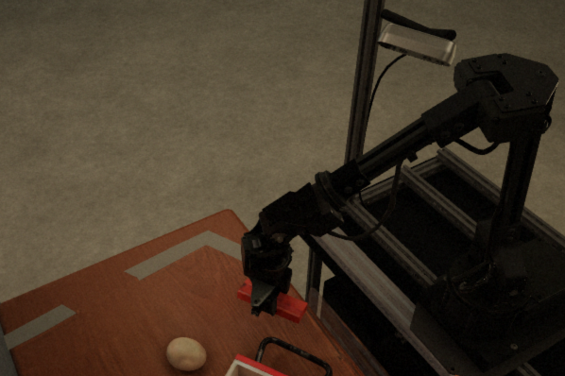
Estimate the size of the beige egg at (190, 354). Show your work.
Real span ≈ 5.3 cm
Endpoints: (166, 354), (205, 354)
Span in the image = 205 − 166 = 39 px
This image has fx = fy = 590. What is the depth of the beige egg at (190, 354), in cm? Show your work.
Depth = focal length × real span / span in the image = 590 × 5.3 / 39 = 80.2 cm
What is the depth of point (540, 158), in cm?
208.8
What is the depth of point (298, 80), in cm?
247.3
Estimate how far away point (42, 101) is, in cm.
242.6
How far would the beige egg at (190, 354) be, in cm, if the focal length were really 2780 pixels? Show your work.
Depth = focal length × real span / span in the image = 2780 × 5.3 / 39 = 377.8 cm
